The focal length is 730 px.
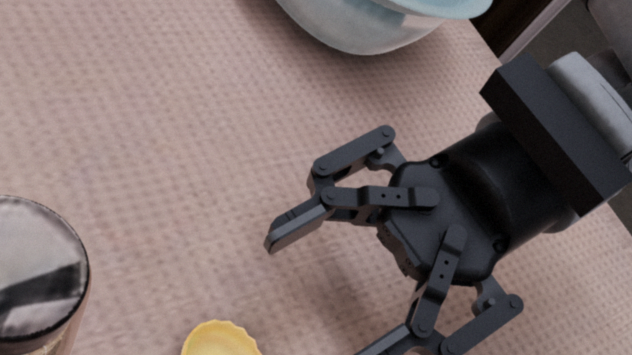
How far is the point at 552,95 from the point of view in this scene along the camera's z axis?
0.40 metres

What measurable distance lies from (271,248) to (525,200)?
149 millimetres

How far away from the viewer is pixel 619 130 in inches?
15.26

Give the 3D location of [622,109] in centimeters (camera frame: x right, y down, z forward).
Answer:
(16.4, -3.6, 39.1)

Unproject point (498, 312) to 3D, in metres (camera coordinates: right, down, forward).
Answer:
(0.102, 0.076, 0.410)

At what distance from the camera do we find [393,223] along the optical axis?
42.4 cm

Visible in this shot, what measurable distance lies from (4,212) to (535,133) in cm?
27.0

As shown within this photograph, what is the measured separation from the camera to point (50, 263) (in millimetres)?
303

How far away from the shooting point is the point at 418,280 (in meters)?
0.43

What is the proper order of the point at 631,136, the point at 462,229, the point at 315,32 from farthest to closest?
the point at 315,32 > the point at 462,229 > the point at 631,136

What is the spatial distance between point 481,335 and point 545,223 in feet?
0.27

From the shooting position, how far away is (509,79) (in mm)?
399

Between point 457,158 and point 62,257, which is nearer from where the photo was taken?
point 62,257

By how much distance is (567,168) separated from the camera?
389 millimetres

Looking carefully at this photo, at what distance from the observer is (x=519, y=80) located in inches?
15.76

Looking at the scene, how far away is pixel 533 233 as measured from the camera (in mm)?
438

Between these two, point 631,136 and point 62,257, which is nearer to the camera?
point 62,257

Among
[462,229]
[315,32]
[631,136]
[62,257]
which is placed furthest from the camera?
[315,32]

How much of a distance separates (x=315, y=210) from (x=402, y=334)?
8.4 cm

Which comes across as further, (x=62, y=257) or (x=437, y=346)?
(x=437, y=346)

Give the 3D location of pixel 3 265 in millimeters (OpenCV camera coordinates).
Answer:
(-126, 35, 292)

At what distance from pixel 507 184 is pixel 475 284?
0.205ft
